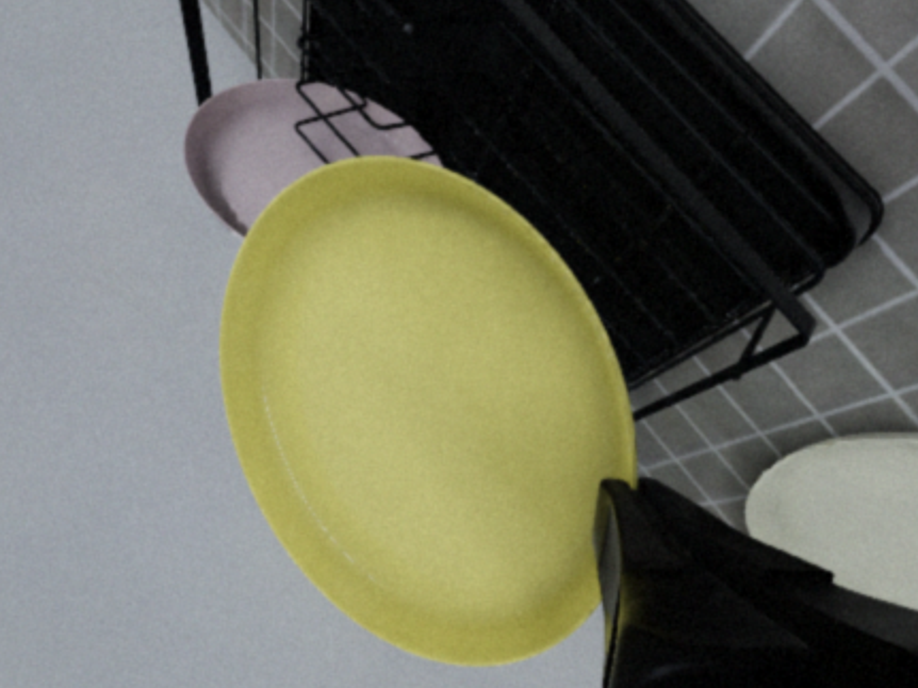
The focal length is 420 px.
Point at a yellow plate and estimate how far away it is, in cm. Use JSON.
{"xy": [433, 495], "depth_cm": 17.0}
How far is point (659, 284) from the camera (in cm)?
28.4
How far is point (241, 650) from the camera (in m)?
0.299
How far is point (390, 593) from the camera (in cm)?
19.3
